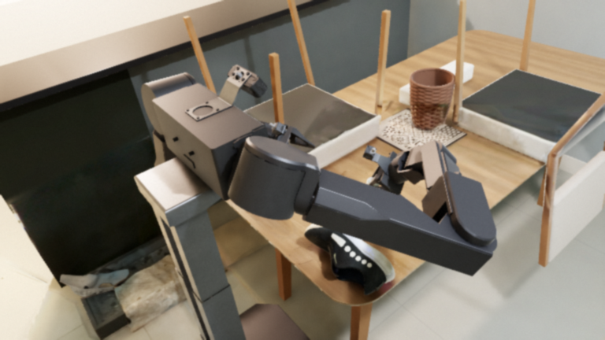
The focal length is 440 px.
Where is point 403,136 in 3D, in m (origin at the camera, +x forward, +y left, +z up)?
(1.655, -0.380, 0.126)

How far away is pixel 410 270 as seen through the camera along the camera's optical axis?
3.792ft

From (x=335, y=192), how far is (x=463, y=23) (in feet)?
3.296

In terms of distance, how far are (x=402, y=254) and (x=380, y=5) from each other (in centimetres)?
204.0

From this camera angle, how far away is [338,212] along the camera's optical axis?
28.64 inches

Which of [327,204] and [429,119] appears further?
[429,119]

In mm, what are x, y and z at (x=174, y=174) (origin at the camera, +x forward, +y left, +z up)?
(895, 260, -9)

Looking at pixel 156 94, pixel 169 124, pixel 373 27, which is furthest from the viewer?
pixel 373 27

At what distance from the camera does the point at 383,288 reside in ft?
3.667

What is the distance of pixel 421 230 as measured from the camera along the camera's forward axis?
0.734 m

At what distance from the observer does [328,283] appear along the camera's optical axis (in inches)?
45.07

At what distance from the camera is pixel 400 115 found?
1.780m

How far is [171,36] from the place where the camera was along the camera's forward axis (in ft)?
6.612

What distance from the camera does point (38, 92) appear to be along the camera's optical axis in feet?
5.435

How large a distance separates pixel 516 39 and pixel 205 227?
6.770 feet

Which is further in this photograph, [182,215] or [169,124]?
[169,124]

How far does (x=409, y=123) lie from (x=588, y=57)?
102.2 centimetres

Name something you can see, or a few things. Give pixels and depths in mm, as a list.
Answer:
- brown woven basket [432,101]: 1579 mm
